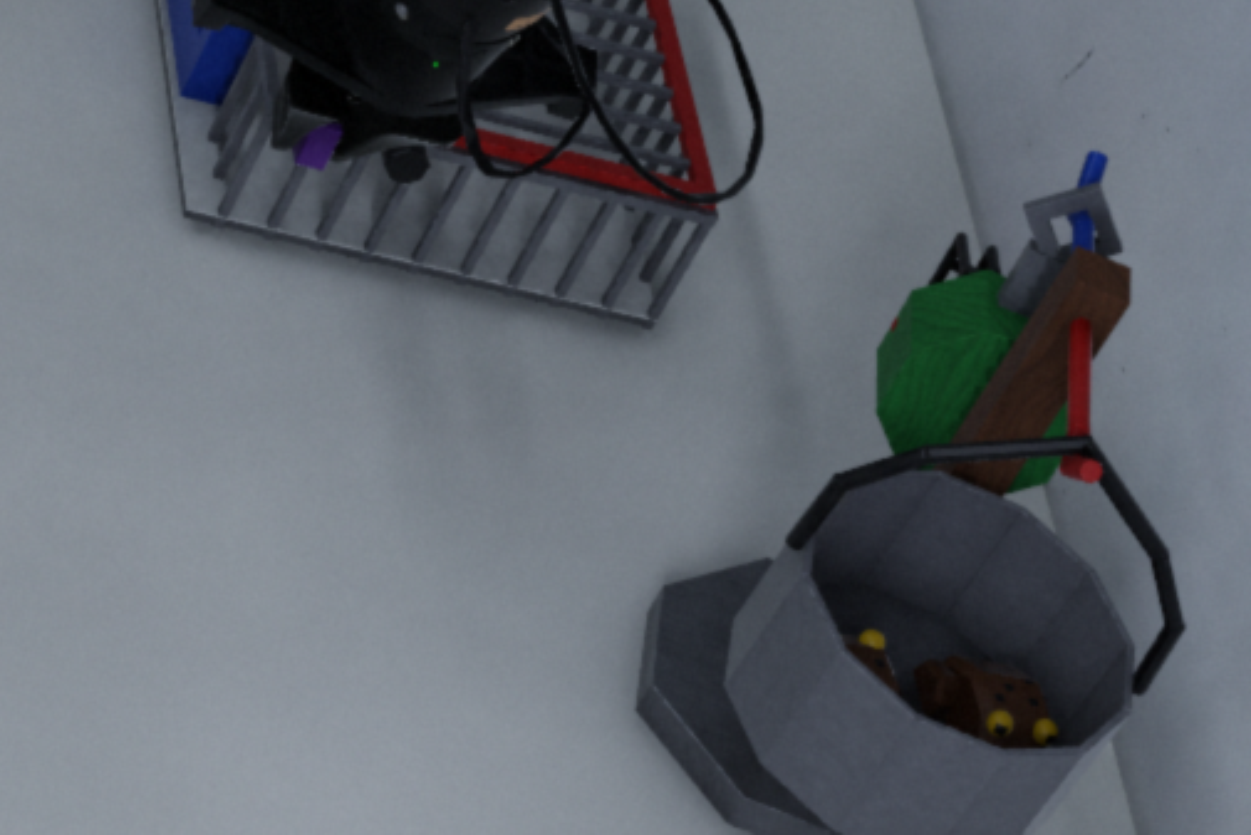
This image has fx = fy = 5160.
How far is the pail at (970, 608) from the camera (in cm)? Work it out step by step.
Actual size ≈ 15.2 cm
Edges: (812, 812), (1097, 446)
Size in pixels = √((1097 - 812)² + (812 - 446)²) = 464 px
Depth = focal length · actual size / size in pixels = 5160 · 15.2 / 464 = 169.0 cm
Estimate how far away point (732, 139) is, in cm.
208.3
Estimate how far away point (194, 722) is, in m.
1.704
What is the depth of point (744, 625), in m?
1.708
